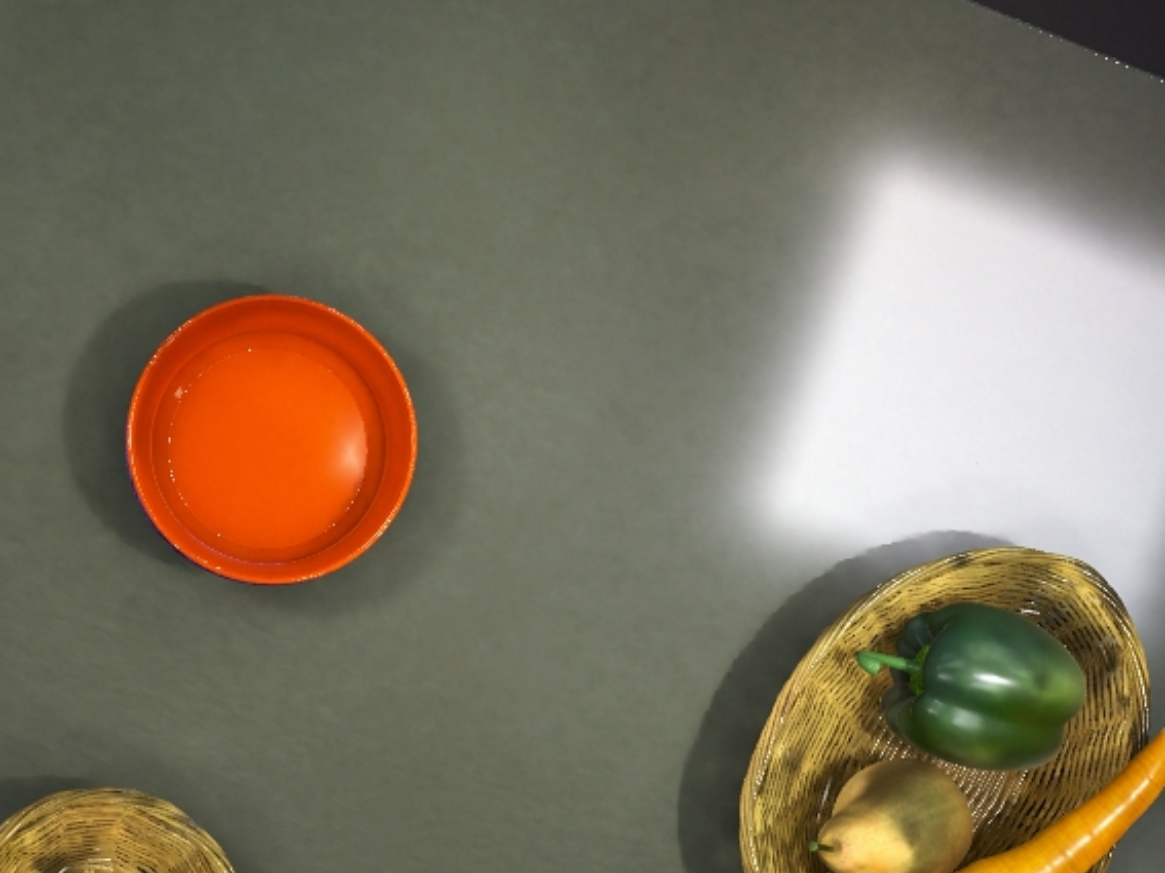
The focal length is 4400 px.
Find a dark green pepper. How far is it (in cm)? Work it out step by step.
Location: (970, 660)
Endpoints: (895, 646), (1064, 730)
Apparent size = sqrt((1064 - 895)**2 + (730 - 646)**2) = 189 px
Real size ~ 9.1 cm
Distance from the camera = focal length * real size / apparent size = 4400 * 9.1 / 189 = 211.9 cm
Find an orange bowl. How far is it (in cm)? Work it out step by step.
Location: (276, 481)
Endpoints: (127, 438), (416, 438)
Apparent size = 416 - 127 = 289 px
Real size ~ 13.8 cm
Distance from the camera = focal length * real size / apparent size = 4400 * 13.8 / 289 = 210.1 cm
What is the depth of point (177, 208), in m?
2.168
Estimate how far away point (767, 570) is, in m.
2.169
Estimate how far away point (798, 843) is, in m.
2.136
